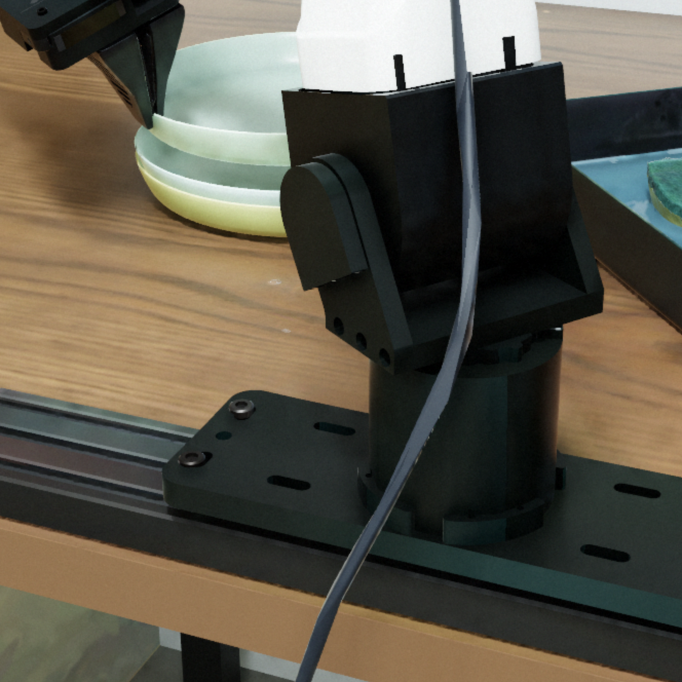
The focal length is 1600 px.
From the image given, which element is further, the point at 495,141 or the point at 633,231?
the point at 633,231

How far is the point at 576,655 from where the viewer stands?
1.690 feet

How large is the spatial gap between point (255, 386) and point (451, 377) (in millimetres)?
225

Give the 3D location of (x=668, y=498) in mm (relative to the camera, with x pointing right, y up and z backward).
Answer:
(109, -53, -536)

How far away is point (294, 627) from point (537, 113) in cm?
19.4

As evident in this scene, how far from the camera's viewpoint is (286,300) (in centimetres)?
76.2

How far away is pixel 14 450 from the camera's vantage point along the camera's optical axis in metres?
0.601

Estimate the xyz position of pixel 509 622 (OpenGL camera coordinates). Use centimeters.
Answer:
(5.5, -9.1, -52.0)

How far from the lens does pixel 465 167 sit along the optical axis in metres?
0.471

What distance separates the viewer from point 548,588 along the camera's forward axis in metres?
0.503

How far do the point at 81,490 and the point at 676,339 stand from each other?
290 mm

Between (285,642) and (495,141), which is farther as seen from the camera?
(285,642)

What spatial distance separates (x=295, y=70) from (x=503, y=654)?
0.507 metres

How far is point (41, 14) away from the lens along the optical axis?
735 millimetres

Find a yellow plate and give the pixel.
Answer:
[219, 210]

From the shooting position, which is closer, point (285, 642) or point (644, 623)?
point (644, 623)

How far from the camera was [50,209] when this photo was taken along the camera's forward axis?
87.0cm

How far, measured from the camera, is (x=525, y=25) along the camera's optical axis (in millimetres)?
489
